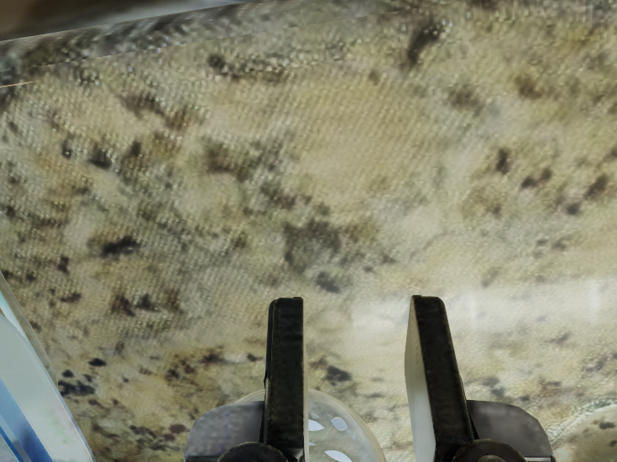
How far back from the lens is pixel (525,428)?
[A] 4.5 inches
[B] 6.3 inches
[A]
Given pixel (272,319) and pixel (515,443), return the one farther from the camera.
[A] pixel (272,319)
[B] pixel (515,443)
[A]
I need to know which is nearer the camera, pixel (407,366) or pixel (431,417).
[A] pixel (407,366)
[B] pixel (431,417)
[B]
distance from pixel (303,431) to pixel (407,366)?
[A] 1.6 inches
[B] 2.8 inches
[A]
What's the depth of pixel (278,397) in this frame?
[A] 4.6 inches
[B] 3.0 inches
[A]
What depth would a depth sensor at the camera report for pixel (303,431)?
[A] 6.9 inches
[B] 4.4 inches
[B]
Between pixel (431,417) and pixel (525,428), how far is it? In inches, please.
0.6 inches
